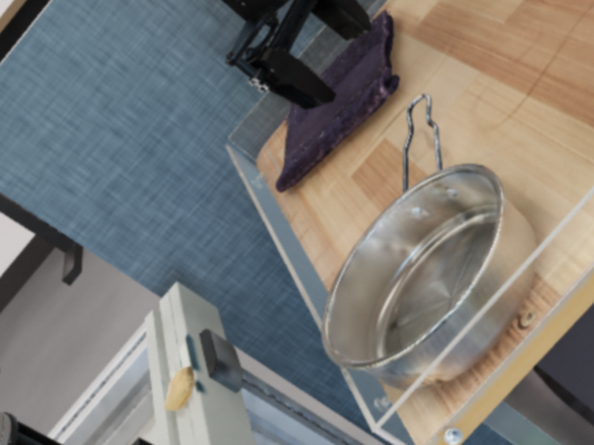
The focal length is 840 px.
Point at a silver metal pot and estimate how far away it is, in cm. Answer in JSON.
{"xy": [441, 266], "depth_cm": 36.5}
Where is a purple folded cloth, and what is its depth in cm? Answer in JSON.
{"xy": [363, 58], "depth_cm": 56.3}
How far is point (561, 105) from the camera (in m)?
0.371
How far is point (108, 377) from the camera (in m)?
0.643
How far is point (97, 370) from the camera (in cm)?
231.1
